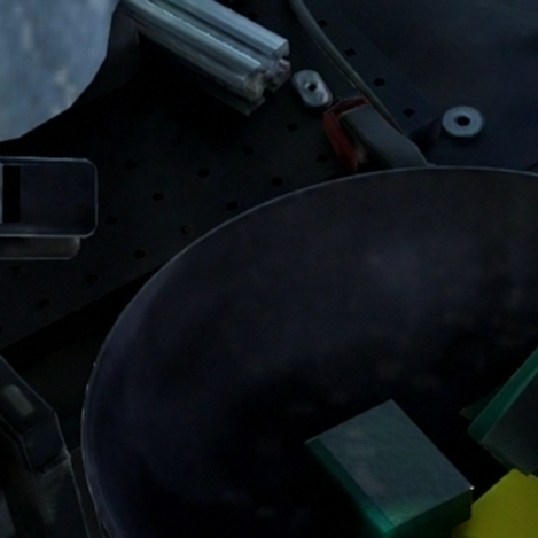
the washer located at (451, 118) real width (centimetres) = 2
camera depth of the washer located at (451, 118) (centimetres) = 114
